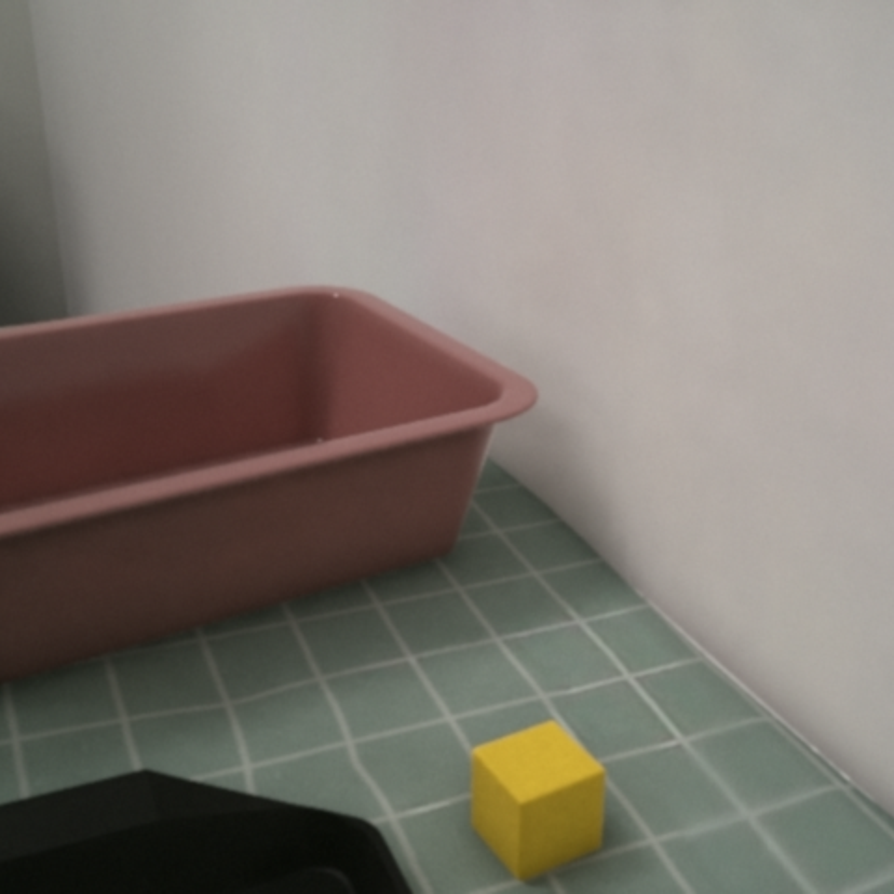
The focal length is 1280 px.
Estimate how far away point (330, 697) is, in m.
0.507
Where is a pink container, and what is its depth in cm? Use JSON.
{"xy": [323, 455], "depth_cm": 51.7}
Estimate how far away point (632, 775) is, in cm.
46.9
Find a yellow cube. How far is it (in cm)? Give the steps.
Pixel: (535, 811)
Edges: (511, 736), (565, 862)
Apparent size = √((565 − 511)² + (862 − 736)²) = 137 px
True size ≈ 4.5 cm
Depth = focal length × true size ÷ apparent size = 1280 × 4.5 ÷ 137 = 42.0 cm
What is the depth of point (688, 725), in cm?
49.9
